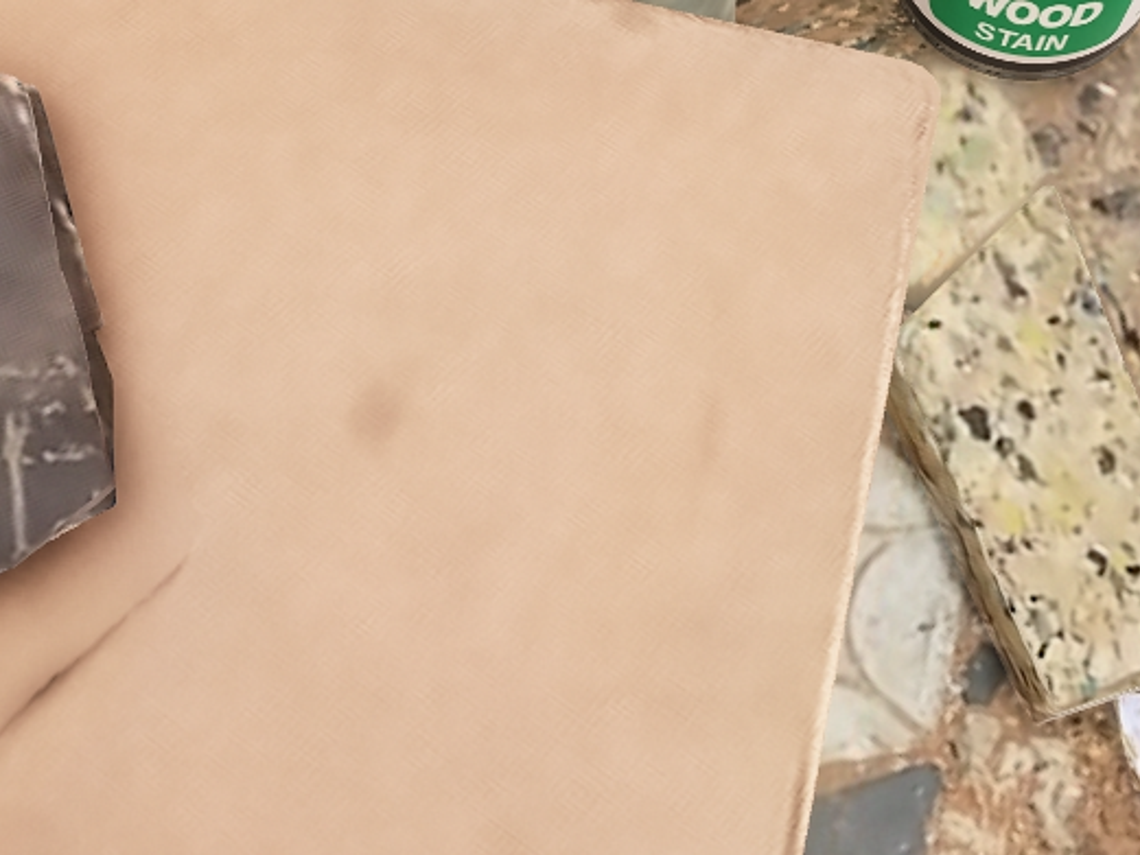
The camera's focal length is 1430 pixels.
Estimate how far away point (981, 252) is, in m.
0.816
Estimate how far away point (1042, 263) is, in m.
0.813
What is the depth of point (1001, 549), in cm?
77.0
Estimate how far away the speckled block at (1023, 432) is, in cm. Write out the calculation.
Actual size ≈ 25.2 cm
Opposite edges: (959, 269), (1126, 694)
Size in pixels = sqrt((1126 - 959)^2 + (694 - 269)^2) = 457 px
Distance = focal length * actual size / size in pixels = 1430 * 25.2 / 457 = 78.9 cm
